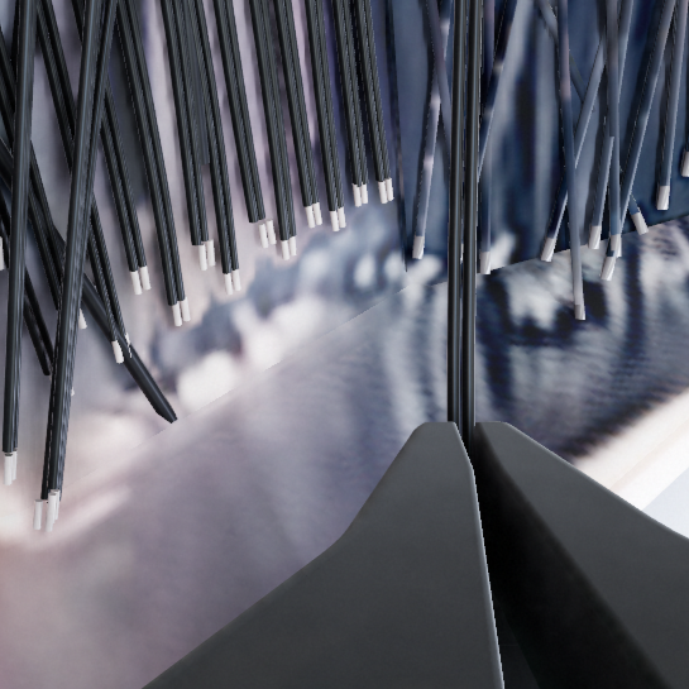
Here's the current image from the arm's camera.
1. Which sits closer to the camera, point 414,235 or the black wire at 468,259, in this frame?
the black wire at 468,259
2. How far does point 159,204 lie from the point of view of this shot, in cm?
13.9 cm
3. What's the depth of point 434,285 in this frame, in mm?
182 mm
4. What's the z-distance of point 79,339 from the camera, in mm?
140 mm
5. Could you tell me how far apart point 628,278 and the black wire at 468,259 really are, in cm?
10.2 cm
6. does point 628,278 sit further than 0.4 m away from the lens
no
